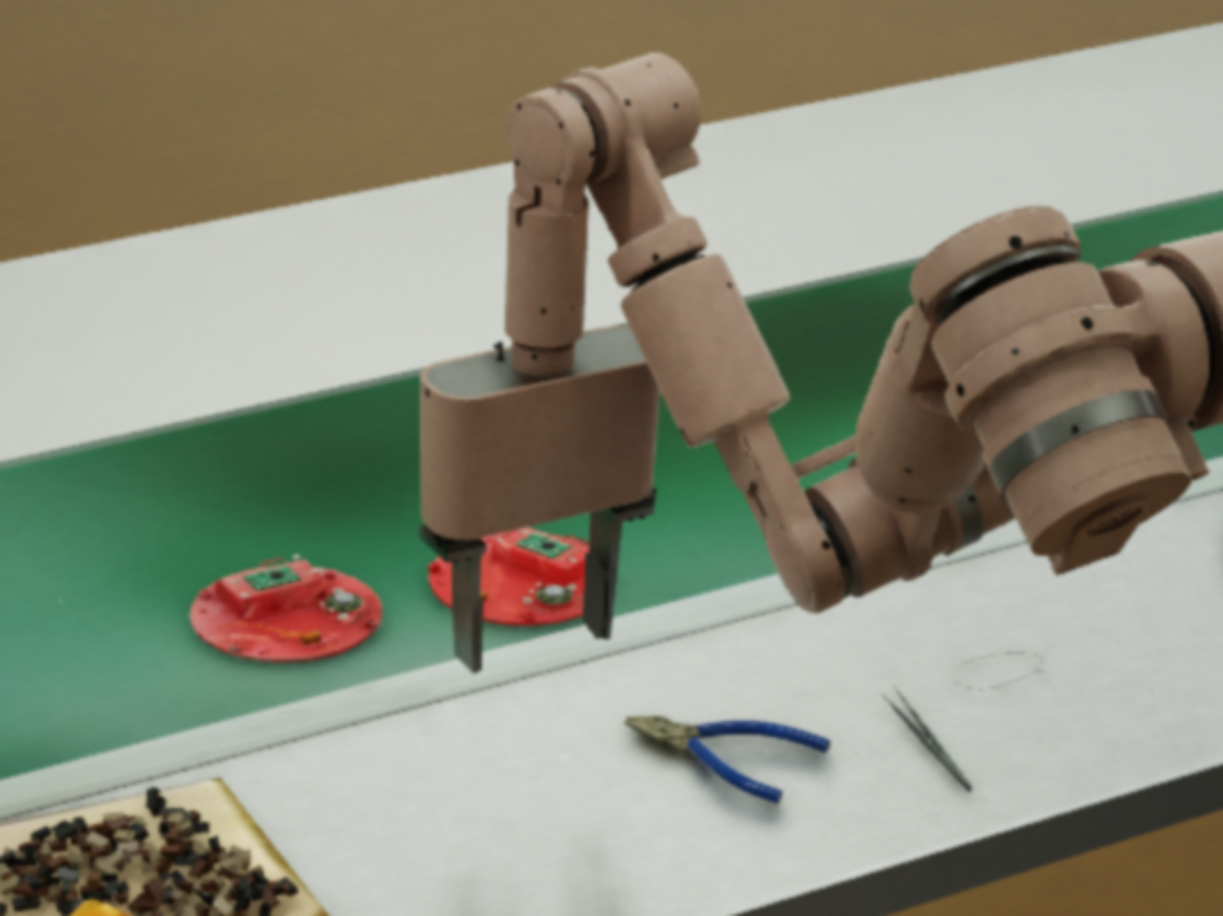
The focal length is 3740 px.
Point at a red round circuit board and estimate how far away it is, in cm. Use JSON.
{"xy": [313, 602], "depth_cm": 250.2}
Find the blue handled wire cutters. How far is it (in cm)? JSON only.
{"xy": [661, 726], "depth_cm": 235.8}
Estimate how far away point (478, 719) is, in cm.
237.8
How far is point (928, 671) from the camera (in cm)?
244.5
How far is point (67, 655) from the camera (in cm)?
244.4
